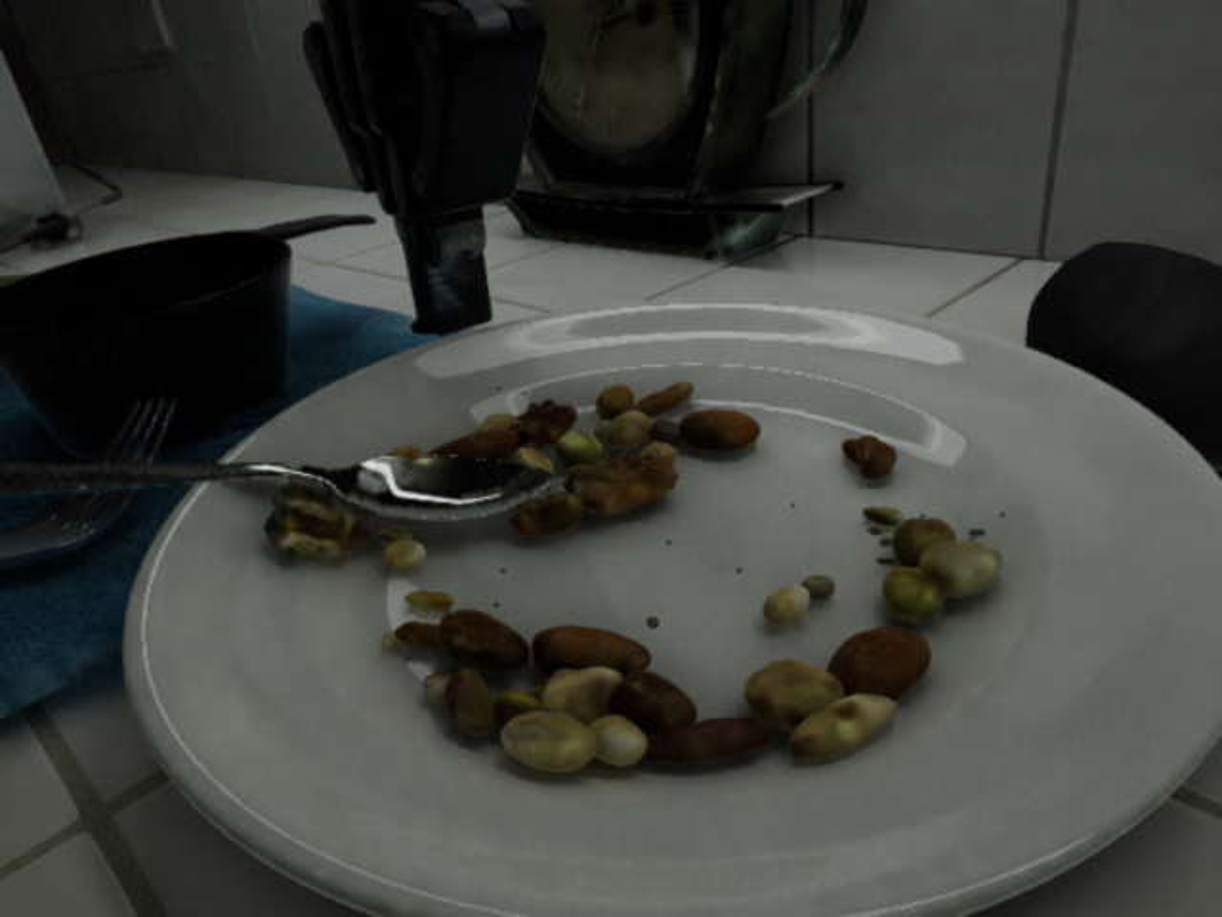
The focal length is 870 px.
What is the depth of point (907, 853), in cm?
10.1
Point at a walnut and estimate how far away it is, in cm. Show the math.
Pixel: (317, 522)
Endpoints: (275, 493), (350, 553)
Size in pixels = √((350 - 275)² + (553 - 493)²) = 96 px
Physical size ≈ 2.1 cm
Distance = focal length · physical size / size in pixels = 870 · 2.1 / 96 = 19.0 cm
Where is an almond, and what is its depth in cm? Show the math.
Pixel: (646, 709)
Endpoints: (618, 684), (686, 725)
Size in pixels = √((686 - 618)² + (725 - 684)²) = 79 px
Physical size ≈ 1.3 cm
Distance = focal length · physical size / size in pixels = 870 · 1.3 / 79 = 14.3 cm
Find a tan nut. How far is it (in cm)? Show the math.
Pixel: (785, 696)
Endpoints: (756, 712), (824, 669)
Size in pixels = √((824 - 756)² + (712 - 669)²) = 80 px
Physical size ≈ 1.3 cm
Distance = focal length · physical size / size in pixels = 870 · 1.3 / 80 = 14.1 cm
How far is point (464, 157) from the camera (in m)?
0.233
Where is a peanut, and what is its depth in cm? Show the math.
Pixel: (980, 566)
Endpoints: (922, 569), (1000, 569)
Size in pixels = 1000 - 922 = 78 px
Physical size ≈ 1.3 cm
Distance = focal length · physical size / size in pixels = 870 · 1.3 / 78 = 14.5 cm
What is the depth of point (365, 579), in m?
0.187
